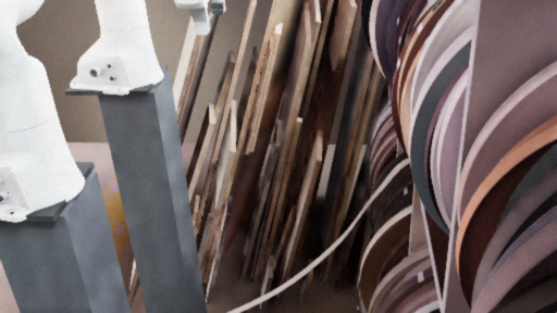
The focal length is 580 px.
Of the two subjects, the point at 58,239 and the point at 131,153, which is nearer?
the point at 58,239

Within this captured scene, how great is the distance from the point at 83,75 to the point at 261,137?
107.3 centimetres

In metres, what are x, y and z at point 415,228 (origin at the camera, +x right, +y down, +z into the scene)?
(0.251, 0.133, 1.060)

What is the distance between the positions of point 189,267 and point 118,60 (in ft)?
2.185

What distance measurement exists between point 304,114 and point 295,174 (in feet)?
1.322

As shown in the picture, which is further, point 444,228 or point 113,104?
point 113,104

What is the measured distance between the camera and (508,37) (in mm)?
539

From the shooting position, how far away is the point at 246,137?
6.780 ft

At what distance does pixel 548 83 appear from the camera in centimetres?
52.2

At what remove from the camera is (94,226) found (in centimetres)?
104.4

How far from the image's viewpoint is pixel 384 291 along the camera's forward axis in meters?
1.070

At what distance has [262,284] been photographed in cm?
231.5

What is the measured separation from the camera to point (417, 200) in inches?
40.55

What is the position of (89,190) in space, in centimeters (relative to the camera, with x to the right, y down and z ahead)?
(-33.6, 6.1, 102.5)

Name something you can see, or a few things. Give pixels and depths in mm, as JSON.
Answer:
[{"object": "brown board offcut", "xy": [279, 127], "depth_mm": 2163}, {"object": "taupe roll", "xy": [415, 280], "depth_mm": 999}, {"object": "dark brown roll", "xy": [400, 223], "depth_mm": 1108}]

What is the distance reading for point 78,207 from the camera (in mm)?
984

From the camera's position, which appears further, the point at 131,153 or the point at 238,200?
the point at 238,200

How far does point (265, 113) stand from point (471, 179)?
172.1 cm
